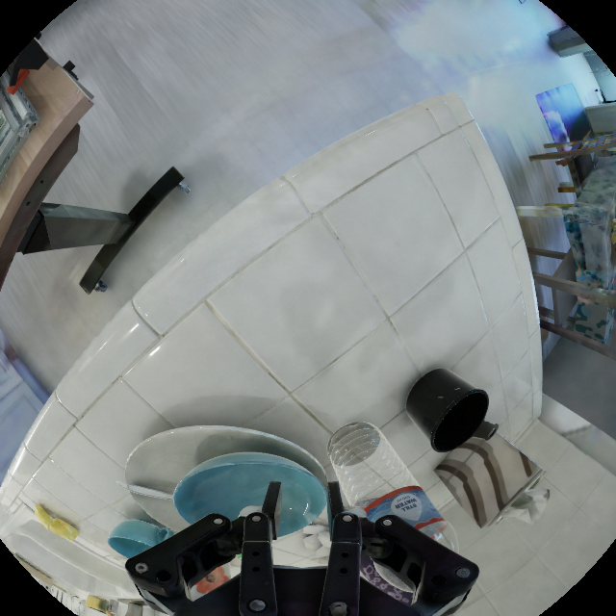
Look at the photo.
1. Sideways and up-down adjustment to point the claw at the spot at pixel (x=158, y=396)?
13.2 centimeters left / 4.6 centimeters up.
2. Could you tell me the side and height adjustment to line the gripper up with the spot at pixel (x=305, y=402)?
0.1 centimeters right / 4.1 centimeters up.
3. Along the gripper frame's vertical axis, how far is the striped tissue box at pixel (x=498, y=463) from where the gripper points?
7.7 centimeters down.
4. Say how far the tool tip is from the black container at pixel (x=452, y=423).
Around 20.2 centimeters.
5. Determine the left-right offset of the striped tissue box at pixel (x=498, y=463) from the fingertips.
25.7 centimeters right.
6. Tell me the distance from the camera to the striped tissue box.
Around 24.7 centimeters.
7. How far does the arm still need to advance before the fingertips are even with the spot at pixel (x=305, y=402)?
Around 9.1 centimeters.
